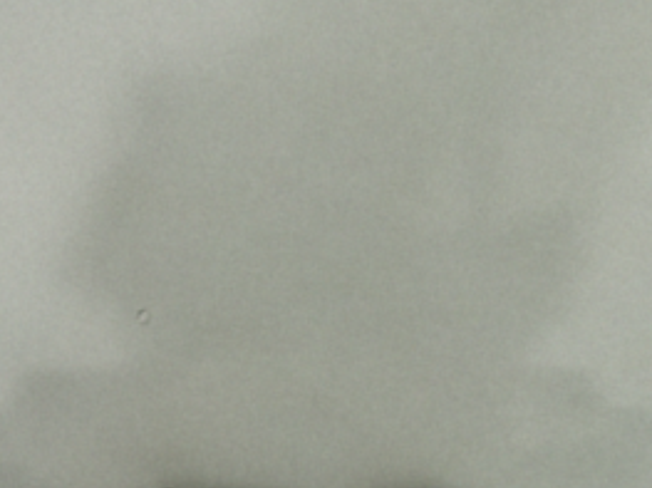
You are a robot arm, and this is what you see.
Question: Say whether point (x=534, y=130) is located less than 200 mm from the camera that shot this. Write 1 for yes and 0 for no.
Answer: 1

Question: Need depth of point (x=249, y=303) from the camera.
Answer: 121 mm

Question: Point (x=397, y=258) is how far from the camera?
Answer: 120 mm

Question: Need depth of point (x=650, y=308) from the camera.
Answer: 124 mm

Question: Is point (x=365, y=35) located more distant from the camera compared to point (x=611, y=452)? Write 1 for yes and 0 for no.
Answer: 0

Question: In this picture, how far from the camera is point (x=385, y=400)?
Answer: 128 mm

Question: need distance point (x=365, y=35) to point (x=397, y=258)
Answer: 37 mm

